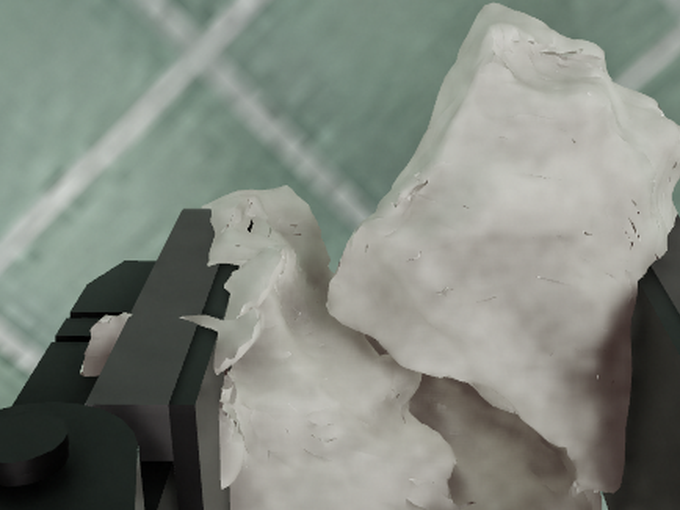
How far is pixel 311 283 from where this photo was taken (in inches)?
3.62

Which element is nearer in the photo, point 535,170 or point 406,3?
point 535,170

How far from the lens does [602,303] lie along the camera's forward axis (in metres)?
0.079

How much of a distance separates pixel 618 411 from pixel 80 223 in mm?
82

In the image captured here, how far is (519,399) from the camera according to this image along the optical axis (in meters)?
0.082

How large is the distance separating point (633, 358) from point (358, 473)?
0.023m

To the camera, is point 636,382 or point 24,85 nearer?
point 636,382

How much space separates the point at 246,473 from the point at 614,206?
0.033 metres

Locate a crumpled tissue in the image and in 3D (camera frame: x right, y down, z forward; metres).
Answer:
(481, 446), at (0.012, 0.016, 0.087)

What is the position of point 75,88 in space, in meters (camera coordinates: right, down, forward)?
(-0.032, -0.020, 0.134)

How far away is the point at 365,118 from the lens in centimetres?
13.5

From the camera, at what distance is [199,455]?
0.066 meters

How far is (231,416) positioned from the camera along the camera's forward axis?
0.074 metres

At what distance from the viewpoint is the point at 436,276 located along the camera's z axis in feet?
0.260

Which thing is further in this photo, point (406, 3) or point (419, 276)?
point (406, 3)

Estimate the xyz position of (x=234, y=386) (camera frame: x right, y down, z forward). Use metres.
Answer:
(-0.007, 0.009, 0.076)

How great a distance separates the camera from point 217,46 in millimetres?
132
